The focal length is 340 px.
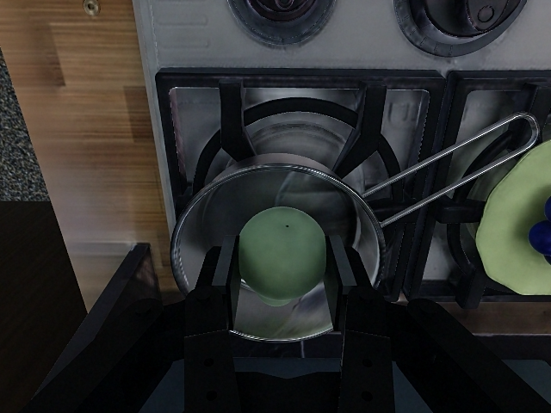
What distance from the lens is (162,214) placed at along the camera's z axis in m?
0.214

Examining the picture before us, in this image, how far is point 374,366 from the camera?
0.084 metres

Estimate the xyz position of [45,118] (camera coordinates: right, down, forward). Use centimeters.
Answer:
(-12.7, -4.8, 18.7)

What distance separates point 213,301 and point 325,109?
0.100 m

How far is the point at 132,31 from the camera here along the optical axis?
6.60 inches

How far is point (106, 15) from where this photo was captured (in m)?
0.165

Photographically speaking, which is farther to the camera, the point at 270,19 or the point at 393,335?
the point at 270,19

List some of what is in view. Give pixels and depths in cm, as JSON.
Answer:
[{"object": "green pear", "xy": [275, 267], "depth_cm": 13.6}]

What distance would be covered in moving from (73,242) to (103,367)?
16.1cm

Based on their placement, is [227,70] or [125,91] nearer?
[227,70]

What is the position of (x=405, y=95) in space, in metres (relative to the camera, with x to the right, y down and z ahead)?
(0.065, -0.055, 0.169)

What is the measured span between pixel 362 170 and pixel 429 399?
113 mm

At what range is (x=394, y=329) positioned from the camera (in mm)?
108

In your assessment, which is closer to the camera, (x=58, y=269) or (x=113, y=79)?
(x=113, y=79)

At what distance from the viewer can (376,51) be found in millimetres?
161

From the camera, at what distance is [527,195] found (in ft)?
0.553

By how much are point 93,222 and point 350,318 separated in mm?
180

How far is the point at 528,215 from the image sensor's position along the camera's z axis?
6.85 inches
